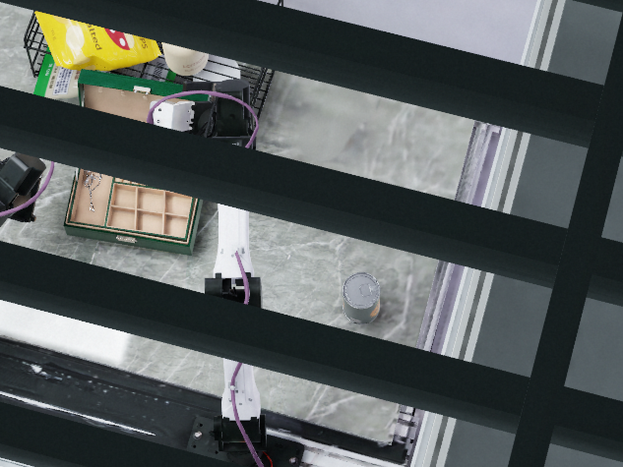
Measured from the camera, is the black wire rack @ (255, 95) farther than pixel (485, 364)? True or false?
false
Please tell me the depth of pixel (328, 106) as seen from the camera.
Depth: 4.46 m.
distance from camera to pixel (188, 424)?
Depth: 4.29 m.
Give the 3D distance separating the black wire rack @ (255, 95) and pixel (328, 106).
Roughly 0.19 m in a straight line.
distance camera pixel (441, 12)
Pixel (441, 12) sits about 4.28 m away.
